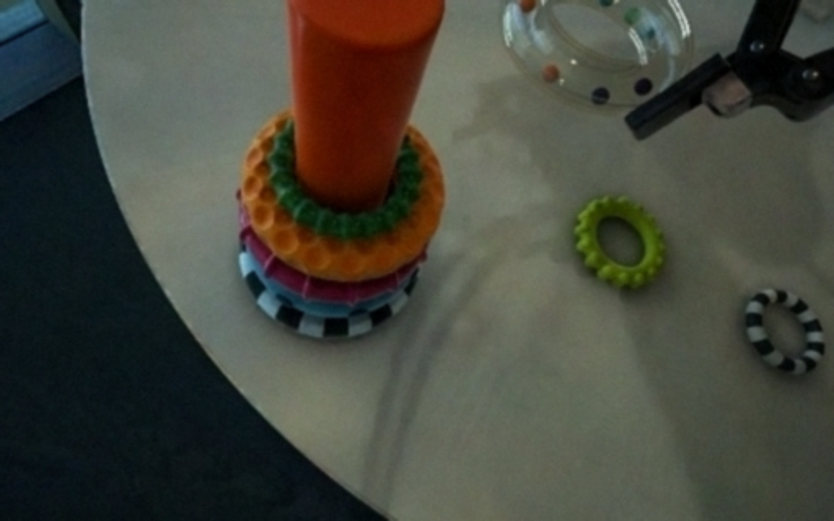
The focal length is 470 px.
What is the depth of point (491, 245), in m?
0.320
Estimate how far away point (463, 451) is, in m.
0.270
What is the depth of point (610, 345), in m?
0.312
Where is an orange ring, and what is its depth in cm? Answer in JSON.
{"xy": [381, 256], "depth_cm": 19.4}
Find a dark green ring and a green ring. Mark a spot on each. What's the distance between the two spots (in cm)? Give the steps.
Dark green ring: pixel (300, 207), depth ~ 18.1 cm
Green ring: pixel (621, 274), depth ~ 32.0 cm
Difference across the image ~ 18.5 cm
Depth difference = 32.0 - 18.1 = 13.9 cm
Total distance = sqrt(difference across the image**2 + depth difference**2) = sqrt(18.5**2 + 13.9**2) = 23.1 cm
